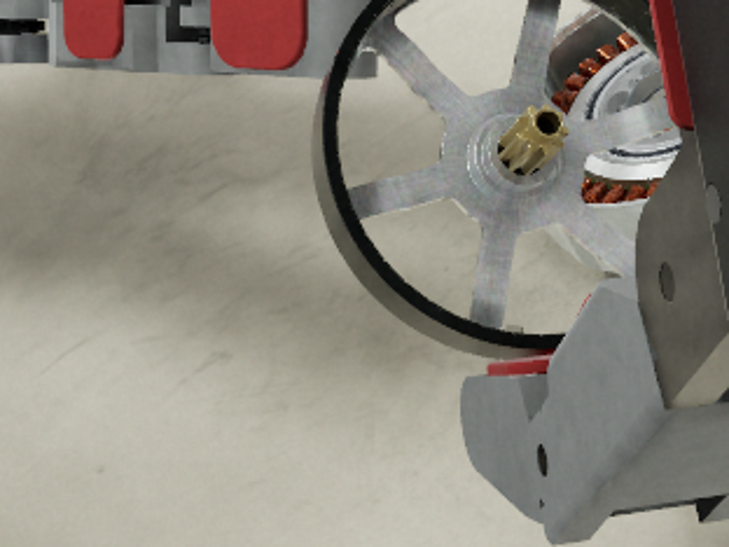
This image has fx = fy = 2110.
Operator: 100 centimetres: is the silver spoked rotor seen at [484, 146] farther than that from the camera?
Robot: no
Operator: How much depth separates point [190, 17] from point [309, 227]? (in centimetres) Roughly is fine.
Robot: 9 centimetres
Operator: What's the depth to point [283, 227]? (in centimetres) Roughly is fine.
Robot: 64 centimetres
Operator: How much distance separates the camera from point [199, 115]? (in centimetres) Roughly is fine.
Robot: 71 centimetres
Operator: From the camera, how far is point [43, 10]? (in centimetres) Roughly is fine.
Robot: 59 centimetres
Operator: I'm trying to tell which is farther from the camera, point [339, 328] or point [505, 445].
Robot: point [339, 328]
